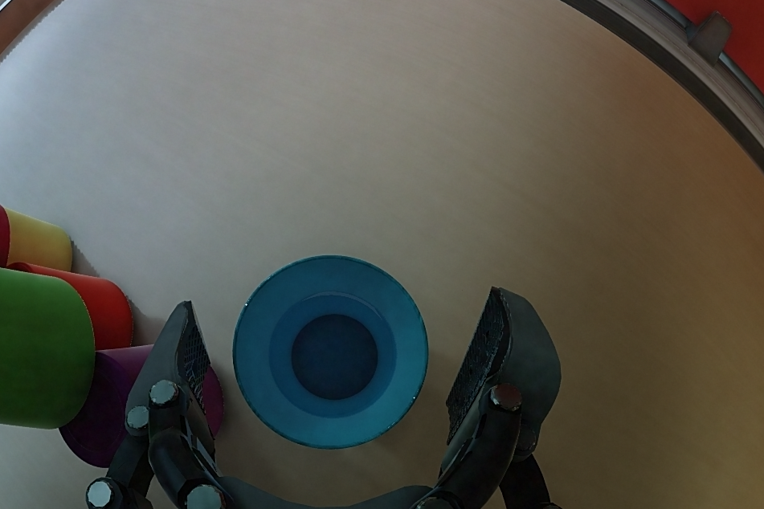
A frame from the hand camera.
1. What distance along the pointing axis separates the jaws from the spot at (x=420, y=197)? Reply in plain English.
0.121 m from the fingertips.
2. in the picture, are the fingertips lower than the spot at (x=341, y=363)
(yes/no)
No.
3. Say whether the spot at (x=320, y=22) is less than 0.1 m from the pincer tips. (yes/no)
No.
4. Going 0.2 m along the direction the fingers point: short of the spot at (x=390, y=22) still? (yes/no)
Yes.
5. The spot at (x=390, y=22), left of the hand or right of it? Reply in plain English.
For the spot at (x=390, y=22), it's right.
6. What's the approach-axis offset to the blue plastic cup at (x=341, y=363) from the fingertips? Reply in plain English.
0.007 m along the approach axis.
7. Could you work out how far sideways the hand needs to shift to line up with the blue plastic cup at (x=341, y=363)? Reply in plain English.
It's 0.002 m right.
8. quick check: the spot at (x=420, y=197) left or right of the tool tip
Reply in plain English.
It's right for the spot at (x=420, y=197).
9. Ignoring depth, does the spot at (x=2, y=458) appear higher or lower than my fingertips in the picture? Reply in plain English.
The spot at (x=2, y=458) is lower in the picture.
